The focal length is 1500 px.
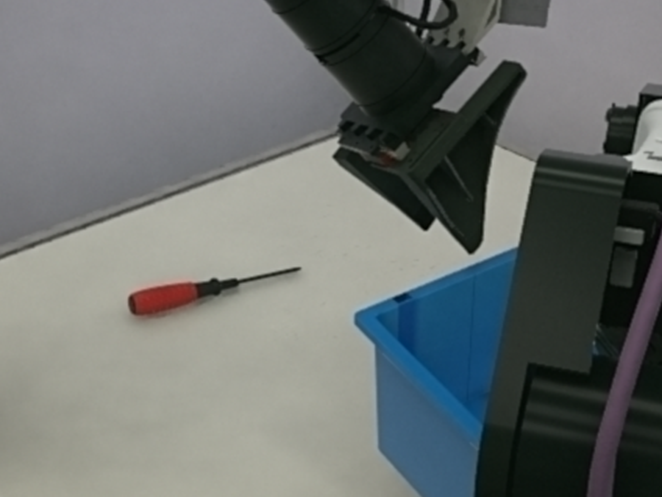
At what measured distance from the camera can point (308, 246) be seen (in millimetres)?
1382

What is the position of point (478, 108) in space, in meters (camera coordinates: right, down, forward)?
(0.090, -0.085, 0.916)

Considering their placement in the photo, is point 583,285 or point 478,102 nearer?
point 583,285

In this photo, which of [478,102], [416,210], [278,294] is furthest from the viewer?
[278,294]

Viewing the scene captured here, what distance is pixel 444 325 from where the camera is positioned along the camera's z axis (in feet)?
3.189

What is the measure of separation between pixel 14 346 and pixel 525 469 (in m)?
0.823

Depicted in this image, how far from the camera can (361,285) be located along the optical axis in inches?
51.99

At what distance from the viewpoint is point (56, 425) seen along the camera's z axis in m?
1.128

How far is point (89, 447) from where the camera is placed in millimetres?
1105

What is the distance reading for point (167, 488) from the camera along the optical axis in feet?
3.492

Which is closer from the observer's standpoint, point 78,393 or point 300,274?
point 78,393

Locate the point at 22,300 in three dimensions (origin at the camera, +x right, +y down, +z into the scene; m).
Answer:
(-0.266, 0.045, 1.288)

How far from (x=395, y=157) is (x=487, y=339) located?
0.157m

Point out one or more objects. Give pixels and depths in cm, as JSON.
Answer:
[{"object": "screwdriver", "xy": [142, 307], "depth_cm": 125.4}]

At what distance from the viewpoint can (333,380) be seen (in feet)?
3.898

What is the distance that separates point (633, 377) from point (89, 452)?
0.729m

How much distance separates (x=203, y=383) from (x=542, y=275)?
733mm

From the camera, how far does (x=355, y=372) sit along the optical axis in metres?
1.198
